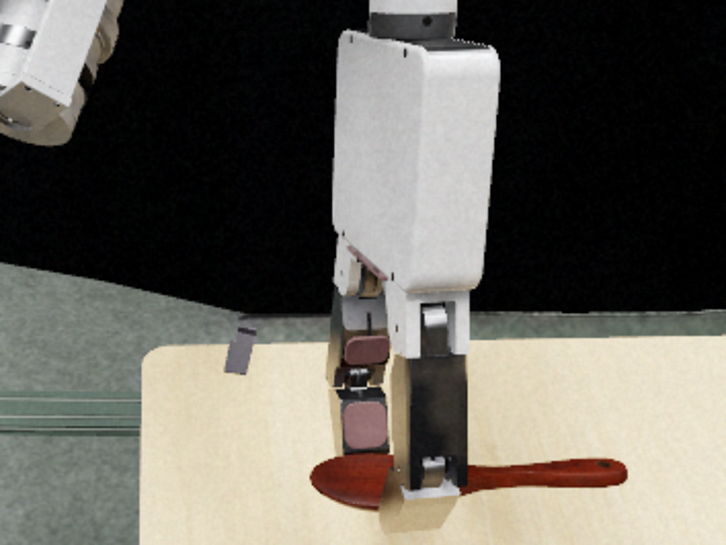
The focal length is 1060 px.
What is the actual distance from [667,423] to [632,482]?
3.20 inches

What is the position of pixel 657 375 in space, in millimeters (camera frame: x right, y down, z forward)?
(253, 92, 968)

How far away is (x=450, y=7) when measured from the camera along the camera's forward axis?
0.589 metres

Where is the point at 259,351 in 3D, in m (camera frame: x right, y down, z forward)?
(-0.092, 0.071, 0.938)

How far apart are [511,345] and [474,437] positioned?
12.7 cm

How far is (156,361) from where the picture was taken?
0.914m

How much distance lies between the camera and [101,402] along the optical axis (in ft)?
5.538

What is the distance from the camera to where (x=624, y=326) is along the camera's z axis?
2018mm

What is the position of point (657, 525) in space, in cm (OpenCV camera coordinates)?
(22.0, 19.3, 83.1)

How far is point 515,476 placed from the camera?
0.705 m

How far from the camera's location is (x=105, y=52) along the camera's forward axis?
0.760 metres

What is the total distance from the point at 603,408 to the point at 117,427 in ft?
3.104

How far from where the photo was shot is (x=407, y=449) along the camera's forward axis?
58.7cm

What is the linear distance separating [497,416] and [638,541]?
15.2cm

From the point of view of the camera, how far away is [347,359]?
2.319 feet

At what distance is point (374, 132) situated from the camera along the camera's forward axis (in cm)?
61.1

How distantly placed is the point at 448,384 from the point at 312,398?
0.325 metres

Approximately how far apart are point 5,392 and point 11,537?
292 mm
